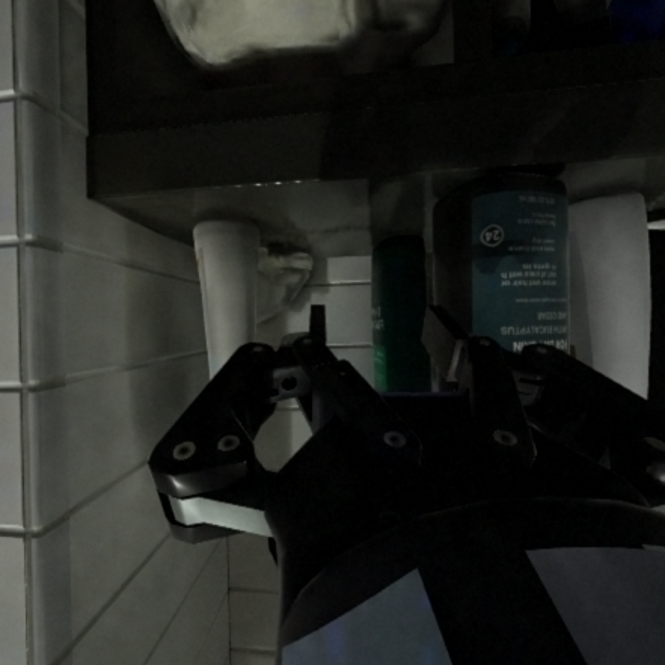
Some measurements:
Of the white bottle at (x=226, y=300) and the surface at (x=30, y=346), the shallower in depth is the surface at (x=30, y=346).
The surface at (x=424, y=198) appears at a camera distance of twenty-one centimetres.
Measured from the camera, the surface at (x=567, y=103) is seventeen centimetres away.
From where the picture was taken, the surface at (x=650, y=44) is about sixteen centimetres away.
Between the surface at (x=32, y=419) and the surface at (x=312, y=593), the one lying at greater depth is the surface at (x=32, y=419).
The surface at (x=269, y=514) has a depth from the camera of seven centimetres.
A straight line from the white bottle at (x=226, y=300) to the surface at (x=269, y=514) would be seventeen centimetres long.
